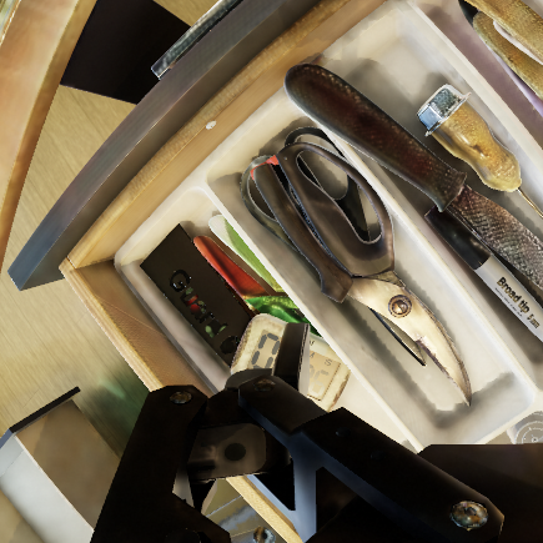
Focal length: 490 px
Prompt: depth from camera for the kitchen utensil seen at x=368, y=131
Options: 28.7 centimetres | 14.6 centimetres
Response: 28.7 centimetres

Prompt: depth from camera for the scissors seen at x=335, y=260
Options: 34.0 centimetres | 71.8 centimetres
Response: 34.0 centimetres

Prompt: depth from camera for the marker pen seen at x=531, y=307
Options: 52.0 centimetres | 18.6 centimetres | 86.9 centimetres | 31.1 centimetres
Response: 31.1 centimetres

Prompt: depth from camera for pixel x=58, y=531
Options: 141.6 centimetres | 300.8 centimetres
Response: 141.6 centimetres

